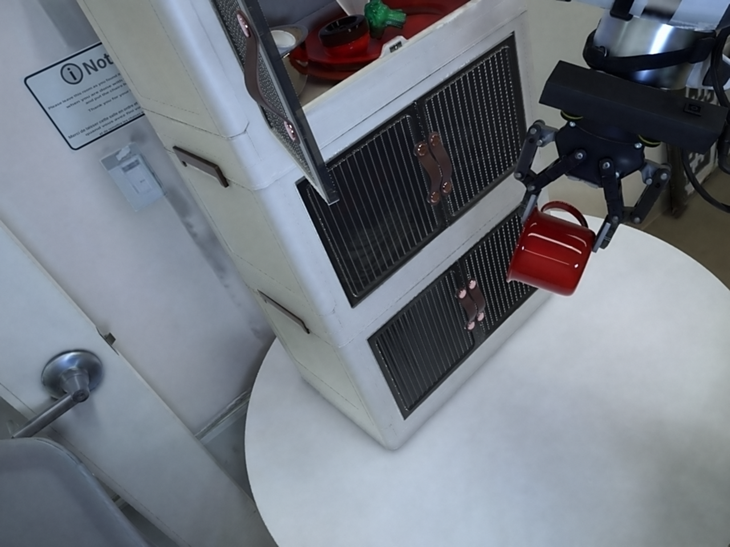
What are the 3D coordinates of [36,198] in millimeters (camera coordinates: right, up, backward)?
(-550, 127, -910)

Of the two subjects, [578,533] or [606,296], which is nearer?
[578,533]

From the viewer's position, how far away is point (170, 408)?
47.82 inches

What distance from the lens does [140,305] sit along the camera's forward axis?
3.553 feet

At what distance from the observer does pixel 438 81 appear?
690 millimetres

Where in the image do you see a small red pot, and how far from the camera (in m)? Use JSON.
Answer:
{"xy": [359, 44], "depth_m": 0.748}

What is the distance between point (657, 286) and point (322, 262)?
26.57 inches

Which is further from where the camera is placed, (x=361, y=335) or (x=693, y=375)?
(x=693, y=375)

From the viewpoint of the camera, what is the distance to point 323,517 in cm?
86.5

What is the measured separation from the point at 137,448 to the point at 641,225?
194.7cm

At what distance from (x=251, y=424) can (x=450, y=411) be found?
15.41 inches

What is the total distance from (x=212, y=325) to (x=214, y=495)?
377 mm

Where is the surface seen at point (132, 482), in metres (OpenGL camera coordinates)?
(-0.454, -0.410, -1.062)

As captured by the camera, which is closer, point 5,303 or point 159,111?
point 159,111

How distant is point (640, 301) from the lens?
38.82 inches

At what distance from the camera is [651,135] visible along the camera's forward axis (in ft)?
1.361

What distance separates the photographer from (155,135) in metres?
0.979

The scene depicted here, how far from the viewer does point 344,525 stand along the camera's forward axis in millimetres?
843
